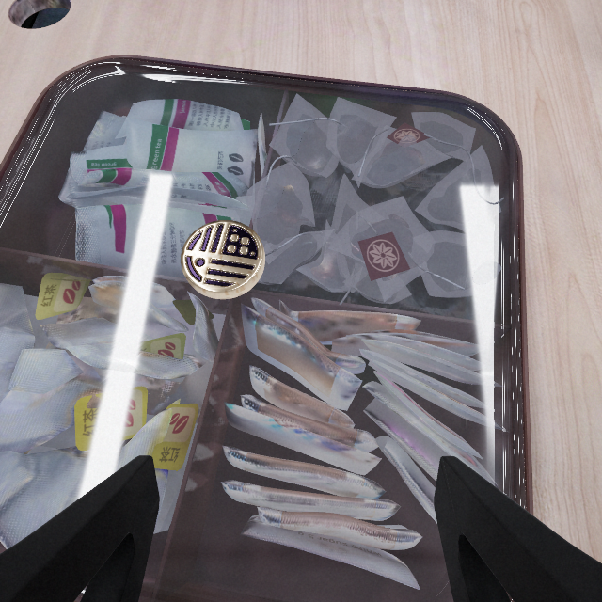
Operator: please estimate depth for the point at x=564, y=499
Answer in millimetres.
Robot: 217 mm
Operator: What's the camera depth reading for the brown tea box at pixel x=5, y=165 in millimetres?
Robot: 224 mm
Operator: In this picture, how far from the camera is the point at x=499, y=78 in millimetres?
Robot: 331 mm
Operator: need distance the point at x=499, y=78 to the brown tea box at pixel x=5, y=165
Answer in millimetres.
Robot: 329 mm
